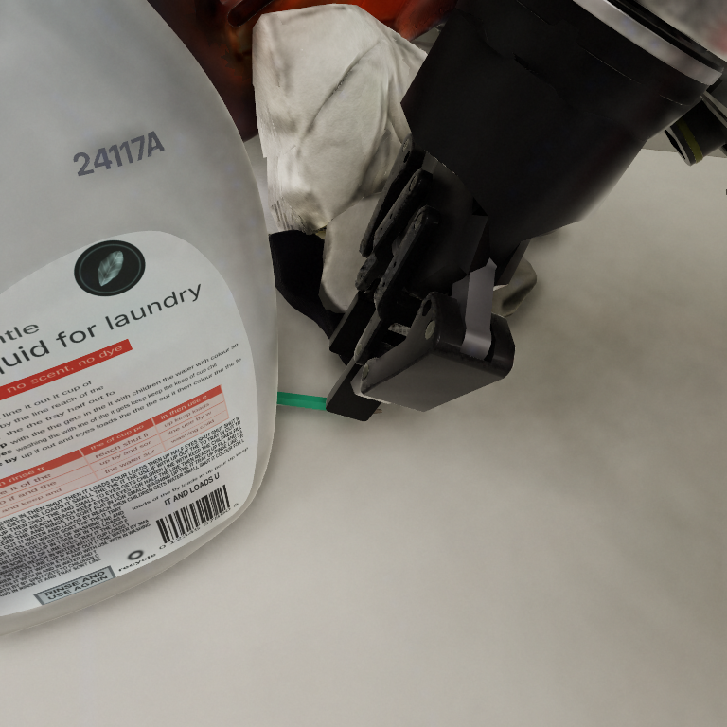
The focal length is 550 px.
Camera-wise, pixel <408, 297> or pixel <369, 167>, which is closer?
Pixel <408, 297>.
Of pixel <380, 350> and pixel <654, 253>, which one is farther from the camera?
Pixel <654, 253>.
I'd like the distance from the camera to pixel <523, 372>. (in cm)
34.9 cm.
I want to know how far pixel <380, 350> is from pixel <654, 253>. (in cm)
34.7 cm.
Is pixel <543, 311> or is pixel <505, 613> the farther one from the camera?
Pixel <543, 311>.
Straight-line distance, pixel <505, 613> to pixel <523, 372> in cm?
15.4 cm.
